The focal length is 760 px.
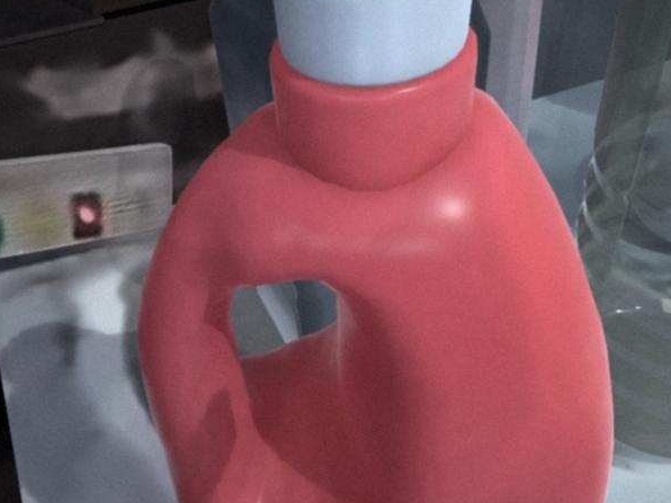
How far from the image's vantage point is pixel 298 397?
231mm

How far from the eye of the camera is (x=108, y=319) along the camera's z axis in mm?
422

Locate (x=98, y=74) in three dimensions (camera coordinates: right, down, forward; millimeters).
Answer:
(-133, -99, 430)

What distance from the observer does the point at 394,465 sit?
0.176 metres

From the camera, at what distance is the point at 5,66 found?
1.332 feet

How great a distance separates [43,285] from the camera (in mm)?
445

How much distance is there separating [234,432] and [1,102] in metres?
0.293

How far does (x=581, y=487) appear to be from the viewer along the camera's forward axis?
7.02 inches

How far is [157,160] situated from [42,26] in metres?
0.092

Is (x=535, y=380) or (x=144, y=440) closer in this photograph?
(x=535, y=380)

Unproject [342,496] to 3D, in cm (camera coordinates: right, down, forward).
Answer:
(0.2, 6.4, 20.2)

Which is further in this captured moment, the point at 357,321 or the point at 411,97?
the point at 357,321

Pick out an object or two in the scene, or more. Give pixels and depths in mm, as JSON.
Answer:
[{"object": "long power strip", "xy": [52, 190], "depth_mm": 422}, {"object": "red jug", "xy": [520, 437], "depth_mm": 167}]

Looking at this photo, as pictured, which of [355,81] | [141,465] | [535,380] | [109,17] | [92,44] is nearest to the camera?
[355,81]

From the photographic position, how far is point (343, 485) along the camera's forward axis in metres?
0.202

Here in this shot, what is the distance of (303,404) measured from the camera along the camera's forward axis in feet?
0.747

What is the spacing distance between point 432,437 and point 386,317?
3.1 centimetres

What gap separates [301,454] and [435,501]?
0.172 ft
